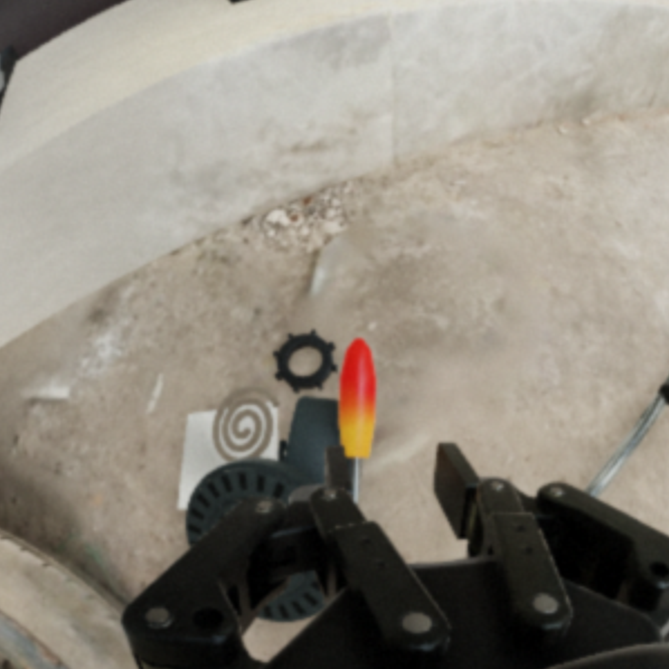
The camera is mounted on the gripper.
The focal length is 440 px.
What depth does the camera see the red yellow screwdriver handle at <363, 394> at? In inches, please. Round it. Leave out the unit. 11
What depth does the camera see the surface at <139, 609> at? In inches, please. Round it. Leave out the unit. 3
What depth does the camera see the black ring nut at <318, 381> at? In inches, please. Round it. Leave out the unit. 14
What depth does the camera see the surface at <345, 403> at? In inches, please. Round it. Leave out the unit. 11
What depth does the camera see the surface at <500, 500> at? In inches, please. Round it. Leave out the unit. 4
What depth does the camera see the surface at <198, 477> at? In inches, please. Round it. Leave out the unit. 12
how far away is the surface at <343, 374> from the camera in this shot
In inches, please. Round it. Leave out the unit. 11
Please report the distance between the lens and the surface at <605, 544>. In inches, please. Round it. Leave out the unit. 4
